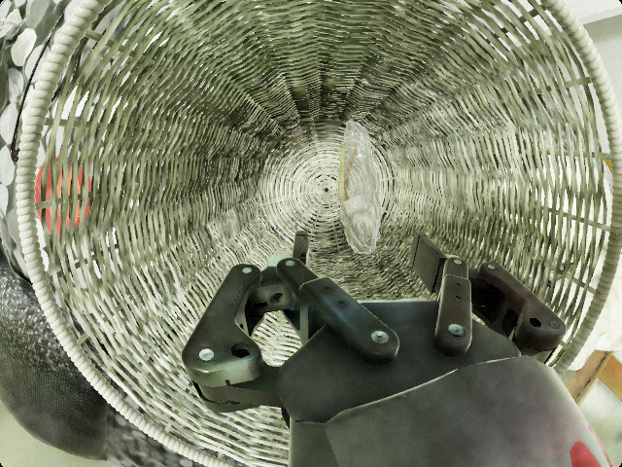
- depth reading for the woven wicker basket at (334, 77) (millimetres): 180
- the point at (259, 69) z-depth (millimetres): 144
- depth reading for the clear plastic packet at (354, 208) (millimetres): 299
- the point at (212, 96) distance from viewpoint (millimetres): 138
